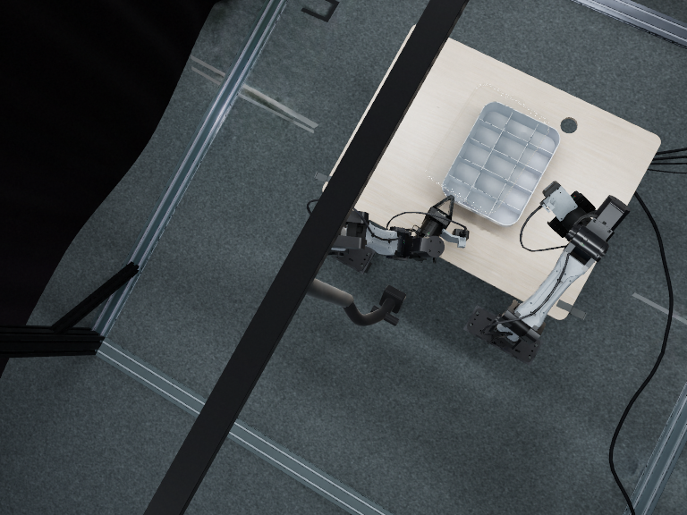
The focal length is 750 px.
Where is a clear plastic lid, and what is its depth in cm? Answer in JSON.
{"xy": [485, 120], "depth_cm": 205.7}
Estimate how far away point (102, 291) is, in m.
2.79
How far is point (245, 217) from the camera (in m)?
2.90
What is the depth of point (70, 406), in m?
2.92
